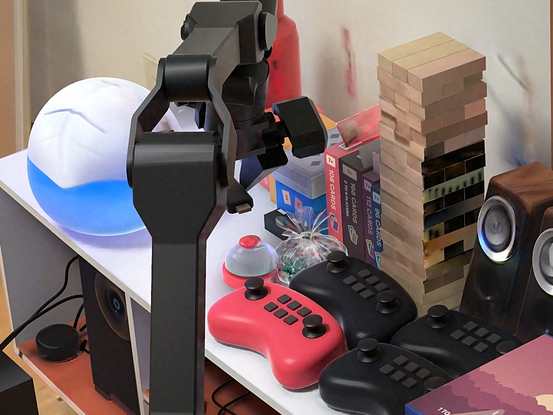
<question>Give the depth of the wooden block @ (440,76) relative to the camera. (in cm) Format: JSON</question>
<answer>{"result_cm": 182}</answer>
<question>Along the viewing direction, how far away is the red game controller @ (255,308)? (in cm) Format: JSON</question>
<answer>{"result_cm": 191}</answer>
<question>camera to the surface at (241,392) distance pls
(in cm) Format: JSON</question>
<answer>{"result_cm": 208}</answer>
<question>Which one is deeper in the image, the surface at (417,379) or the surface at (80,385)? Format: JSON</question>
<answer>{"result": "surface at (80,385)"}</answer>
<question>does the surface at (218,74) sit closer to the lens than the surface at (319,171) does
Format: JSON</question>
<answer>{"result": true}</answer>
<question>In this image, is the surface at (108,397) over 100 cm away from the camera? Format: JSON</question>
<answer>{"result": true}</answer>
<question>Please estimate how far the wooden block @ (440,76) lies from the surface at (94,399). (in cm) Format: JSON</question>
<answer>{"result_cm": 68}</answer>
